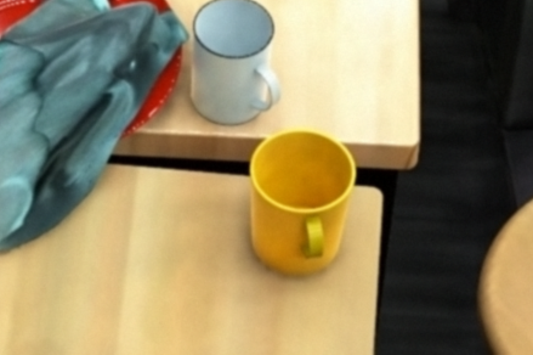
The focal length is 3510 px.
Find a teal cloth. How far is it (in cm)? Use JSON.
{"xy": [88, 79], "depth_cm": 312.6}
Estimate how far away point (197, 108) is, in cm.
321.0
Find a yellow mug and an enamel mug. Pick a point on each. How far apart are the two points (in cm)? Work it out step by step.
Yellow mug: pixel (298, 212), depth ≈ 301.7 cm
Enamel mug: pixel (245, 48), depth ≈ 322.4 cm
Difference across the image ≈ 14.1 cm
Depth difference = 322.4 - 301.7 = 20.7 cm
Straight-line distance = sqrt(difference across the image^2 + depth difference^2) = sqrt(14.1^2 + 20.7^2) = 25.0 cm
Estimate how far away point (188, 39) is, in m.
3.271
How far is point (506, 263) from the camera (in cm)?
351.3
